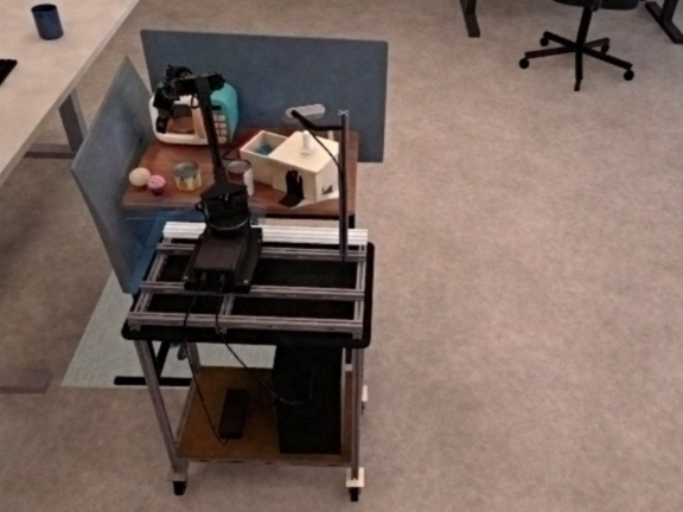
Range to the point at (613, 427)?
A. 0.22 meters
B. 1.98 meters
C. 0.46 meters
D. 0.96 meters
B
what depth is the point at (107, 422) at
A. 2.02 meters
B. 1.34 meters
A
Depth reading at the point at (607, 405)?
A. 2.04 meters
B. 1.31 meters
A
